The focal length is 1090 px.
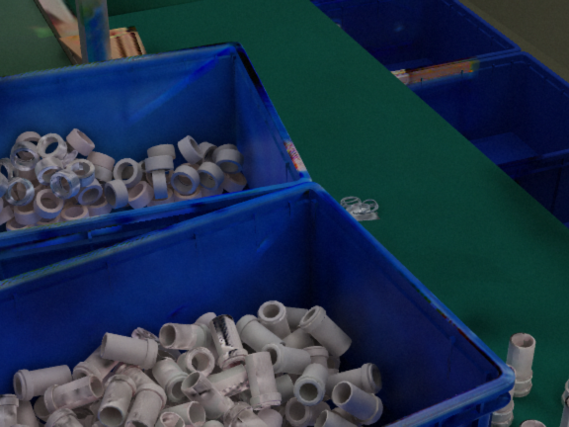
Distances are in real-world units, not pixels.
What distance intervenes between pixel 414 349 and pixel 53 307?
0.339 meters

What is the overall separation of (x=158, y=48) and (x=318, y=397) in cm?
92.0

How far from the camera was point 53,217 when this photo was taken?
1343 mm

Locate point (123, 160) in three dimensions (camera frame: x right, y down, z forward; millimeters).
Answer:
(-204, -67, 1380)

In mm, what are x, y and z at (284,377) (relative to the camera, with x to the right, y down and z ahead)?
(0, 157, 1049)

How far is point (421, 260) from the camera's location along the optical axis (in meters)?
1.301

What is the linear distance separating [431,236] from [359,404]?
379mm

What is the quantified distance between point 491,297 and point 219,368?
0.344m

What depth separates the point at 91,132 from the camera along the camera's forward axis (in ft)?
4.587

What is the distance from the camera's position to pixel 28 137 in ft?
4.443

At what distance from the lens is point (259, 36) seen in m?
1.822

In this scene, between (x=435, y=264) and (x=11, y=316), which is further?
(x=435, y=264)

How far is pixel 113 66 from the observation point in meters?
1.361

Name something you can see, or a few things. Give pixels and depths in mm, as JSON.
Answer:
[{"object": "packed fitting", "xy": [117, 403], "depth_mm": 964}]

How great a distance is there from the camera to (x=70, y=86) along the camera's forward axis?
1.357 metres

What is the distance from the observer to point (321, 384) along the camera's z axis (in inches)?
39.83

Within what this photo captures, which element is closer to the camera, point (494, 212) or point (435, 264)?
point (435, 264)
